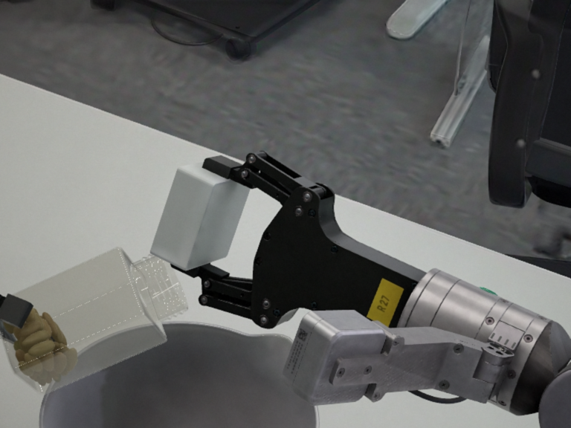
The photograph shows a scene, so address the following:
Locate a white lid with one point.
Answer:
[216, 215]

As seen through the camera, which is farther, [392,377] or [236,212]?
[236,212]

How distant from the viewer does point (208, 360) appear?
1165 mm

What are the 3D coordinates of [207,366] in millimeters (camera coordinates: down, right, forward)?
(124, -63, 1168)

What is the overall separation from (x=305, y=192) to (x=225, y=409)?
39.1cm

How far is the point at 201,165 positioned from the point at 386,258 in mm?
126

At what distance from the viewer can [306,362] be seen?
0.70 metres

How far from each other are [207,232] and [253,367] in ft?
1.02

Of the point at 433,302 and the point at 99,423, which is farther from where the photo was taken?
the point at 99,423

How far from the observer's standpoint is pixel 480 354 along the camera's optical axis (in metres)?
0.76

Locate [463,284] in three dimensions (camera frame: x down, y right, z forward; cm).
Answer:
(4.0, 10.0, 81.4)

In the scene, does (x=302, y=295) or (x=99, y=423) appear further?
(x=99, y=423)

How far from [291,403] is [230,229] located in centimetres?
27.6

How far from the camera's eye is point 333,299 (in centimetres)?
83.6

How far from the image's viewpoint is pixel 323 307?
0.84 meters

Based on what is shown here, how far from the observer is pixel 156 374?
1171 mm

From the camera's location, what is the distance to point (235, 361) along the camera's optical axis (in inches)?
45.53

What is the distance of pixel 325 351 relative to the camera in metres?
0.69
